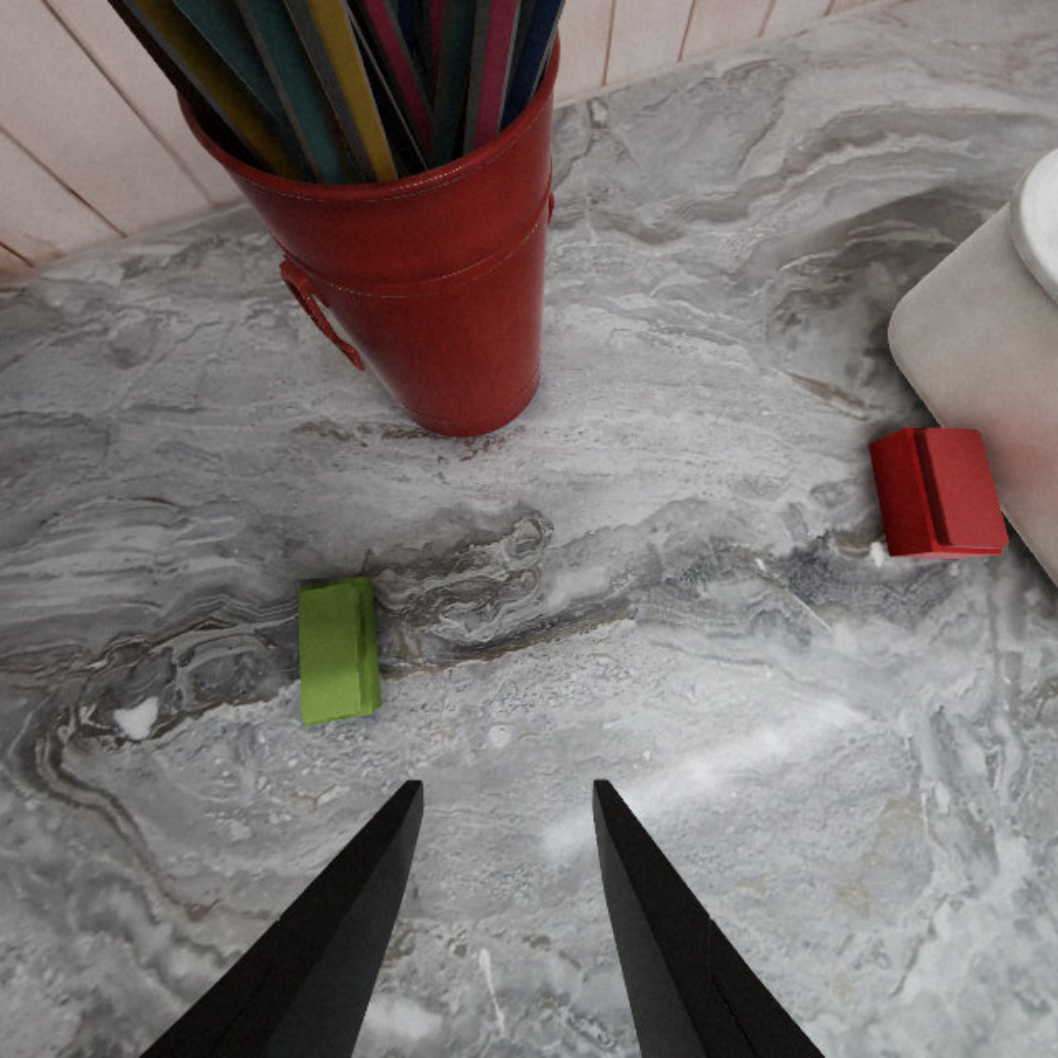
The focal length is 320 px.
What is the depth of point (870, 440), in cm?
17.9
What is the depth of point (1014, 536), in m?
0.17
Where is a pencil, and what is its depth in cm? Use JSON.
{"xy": [395, 57], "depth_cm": 8.7}
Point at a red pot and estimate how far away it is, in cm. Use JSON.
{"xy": [480, 228], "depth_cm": 8.5}
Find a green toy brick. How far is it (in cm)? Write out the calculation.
Pixel: (336, 645)
Opposite edges: (332, 581), (342, 718)
Size in pixels = sqrt((342 - 332)**2 + (718 - 581)**2) = 137 px
Physical size ~ 6.2 cm
Distance = focal length * physical size / size in pixels = 320 * 6.2 / 137 = 14.5 cm
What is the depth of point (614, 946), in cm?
13.6
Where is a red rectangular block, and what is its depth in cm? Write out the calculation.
Pixel: (929, 516)
Opposite edges: (926, 428), (950, 558)
Size in pixels = sqrt((950 - 926)**2 + (558 - 428)**2) = 132 px
Physical size ~ 6.4 cm
Distance = focal length * physical size / size in pixels = 320 * 6.4 / 132 = 15.5 cm
